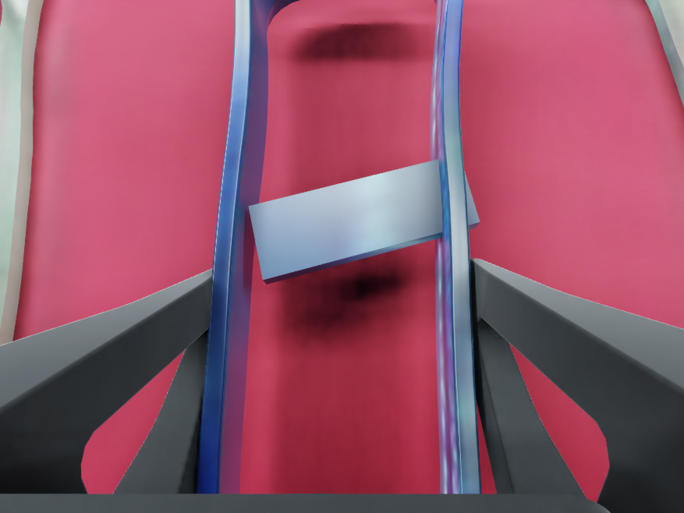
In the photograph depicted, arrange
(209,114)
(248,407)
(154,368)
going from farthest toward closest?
(209,114) > (248,407) > (154,368)

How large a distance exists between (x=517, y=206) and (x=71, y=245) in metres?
0.130

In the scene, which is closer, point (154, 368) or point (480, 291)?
point (154, 368)

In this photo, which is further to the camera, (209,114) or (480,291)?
(209,114)

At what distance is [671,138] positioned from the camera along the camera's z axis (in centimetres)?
15.2

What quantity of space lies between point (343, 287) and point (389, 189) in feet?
0.123

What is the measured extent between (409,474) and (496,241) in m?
0.068

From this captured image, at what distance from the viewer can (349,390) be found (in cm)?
13.6

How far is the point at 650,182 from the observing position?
149 millimetres

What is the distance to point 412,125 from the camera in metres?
0.155

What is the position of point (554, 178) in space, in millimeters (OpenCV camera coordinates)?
(64, -23, 150)

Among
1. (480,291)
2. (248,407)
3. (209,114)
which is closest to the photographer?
(480,291)

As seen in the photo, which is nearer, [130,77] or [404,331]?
[404,331]

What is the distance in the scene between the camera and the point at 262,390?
13.6 cm

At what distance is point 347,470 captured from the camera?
131 mm

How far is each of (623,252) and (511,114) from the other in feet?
0.172

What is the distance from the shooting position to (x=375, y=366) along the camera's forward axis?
0.451ft

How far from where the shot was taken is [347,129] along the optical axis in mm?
154

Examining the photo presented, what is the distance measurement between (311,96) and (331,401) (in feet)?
0.299

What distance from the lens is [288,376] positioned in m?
0.137

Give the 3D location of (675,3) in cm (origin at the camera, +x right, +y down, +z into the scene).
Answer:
(10.6, -8.0, 15.7)

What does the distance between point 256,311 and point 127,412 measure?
0.042 m

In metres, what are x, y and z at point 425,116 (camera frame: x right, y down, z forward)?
(0.026, -0.043, 0.155)
